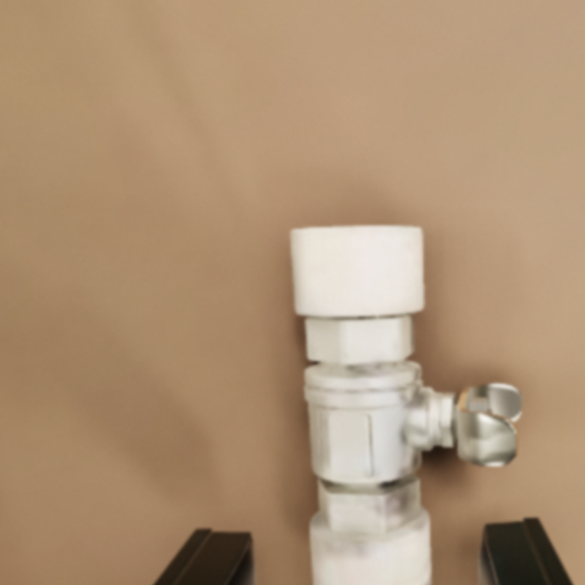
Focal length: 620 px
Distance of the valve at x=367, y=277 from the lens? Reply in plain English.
Close to 5.8 inches.
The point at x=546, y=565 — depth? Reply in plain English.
Around 4.9 inches.
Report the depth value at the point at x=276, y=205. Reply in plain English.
About 7.2 inches.
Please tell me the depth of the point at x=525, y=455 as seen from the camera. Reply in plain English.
It's 6.8 inches away.
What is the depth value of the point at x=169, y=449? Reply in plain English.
Approximately 7.6 inches.
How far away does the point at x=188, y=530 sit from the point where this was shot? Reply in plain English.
It's about 7.6 inches away.
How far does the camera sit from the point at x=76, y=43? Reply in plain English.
Roughly 7.5 inches from the viewpoint.
